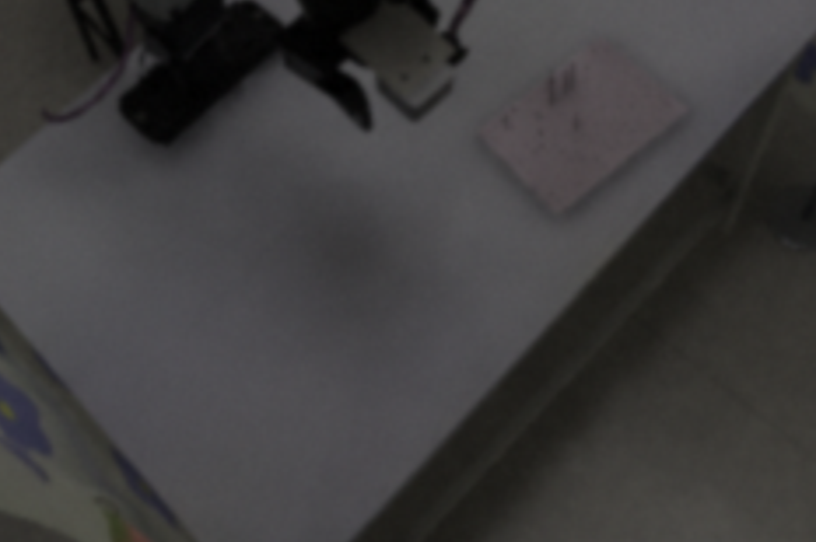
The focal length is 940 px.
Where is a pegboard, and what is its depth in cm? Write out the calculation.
Pixel: (635, 110)
Opposite edges: (515, 176), (643, 73)
Apparent size = sqrt((643 - 515)**2 + (176 - 73)**2) = 164 px
Physical size ~ 17.8 cm
Depth = focal length * physical size / apparent size = 940 * 17.8 / 164 = 102.0 cm
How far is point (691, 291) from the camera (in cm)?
163.3
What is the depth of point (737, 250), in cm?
165.5
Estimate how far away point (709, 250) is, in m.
1.664
